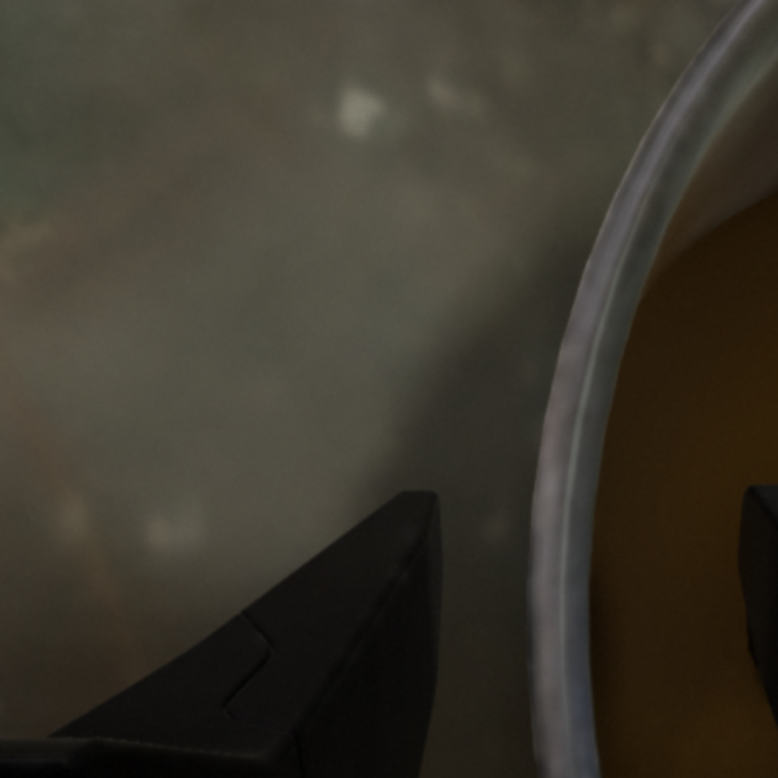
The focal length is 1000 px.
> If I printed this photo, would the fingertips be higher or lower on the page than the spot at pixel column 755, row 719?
higher
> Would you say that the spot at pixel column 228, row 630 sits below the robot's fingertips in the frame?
yes
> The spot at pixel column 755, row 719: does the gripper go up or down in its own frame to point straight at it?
down
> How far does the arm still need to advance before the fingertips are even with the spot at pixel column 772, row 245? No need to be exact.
6 centimeters
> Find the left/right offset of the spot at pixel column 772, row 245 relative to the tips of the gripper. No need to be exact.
3 centimeters to the right
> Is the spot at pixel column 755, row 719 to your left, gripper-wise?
no
